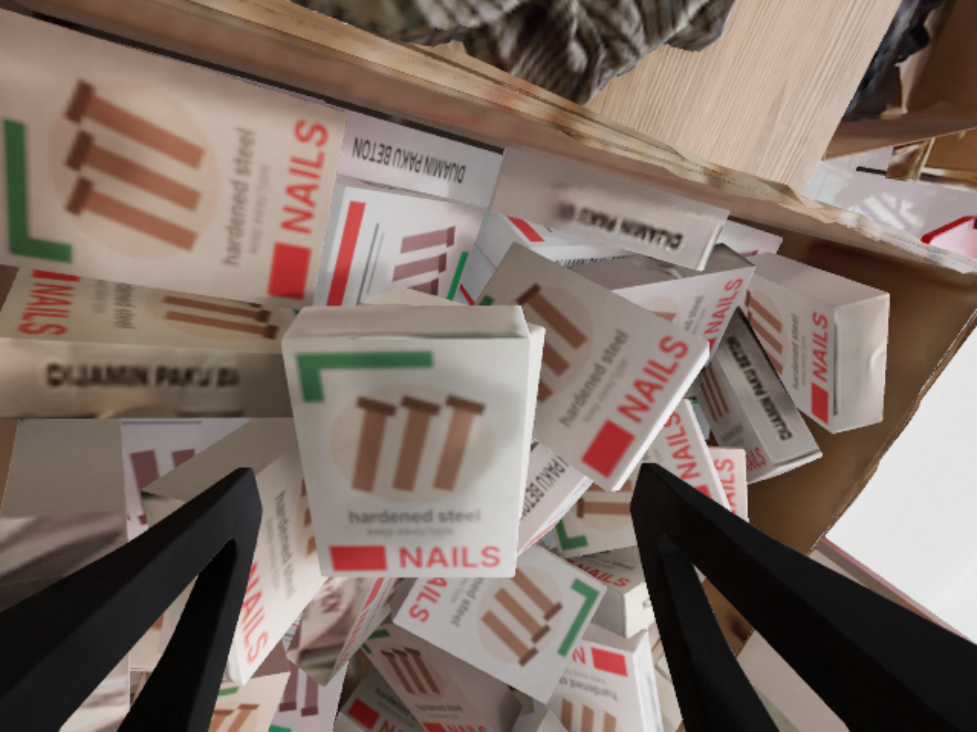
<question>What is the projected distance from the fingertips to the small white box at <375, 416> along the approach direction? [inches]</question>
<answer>1.5 in</answer>
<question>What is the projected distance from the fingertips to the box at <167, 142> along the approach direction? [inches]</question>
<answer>3.2 in</answer>
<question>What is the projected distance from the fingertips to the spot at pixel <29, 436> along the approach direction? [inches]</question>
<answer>1.2 in</answer>
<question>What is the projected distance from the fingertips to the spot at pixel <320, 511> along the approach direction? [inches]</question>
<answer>1.4 in</answer>
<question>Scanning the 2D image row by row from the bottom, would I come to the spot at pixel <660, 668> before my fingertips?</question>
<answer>yes</answer>
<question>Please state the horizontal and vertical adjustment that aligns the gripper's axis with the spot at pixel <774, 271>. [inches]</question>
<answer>right: 7.0 in; down: 0.9 in</answer>
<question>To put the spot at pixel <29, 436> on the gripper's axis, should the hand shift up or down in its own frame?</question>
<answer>down</answer>
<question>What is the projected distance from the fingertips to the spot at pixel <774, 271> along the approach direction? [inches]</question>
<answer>7.2 in</answer>
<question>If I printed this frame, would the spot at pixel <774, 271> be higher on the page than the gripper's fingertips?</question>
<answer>yes</answer>
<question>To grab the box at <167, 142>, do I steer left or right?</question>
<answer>left</answer>
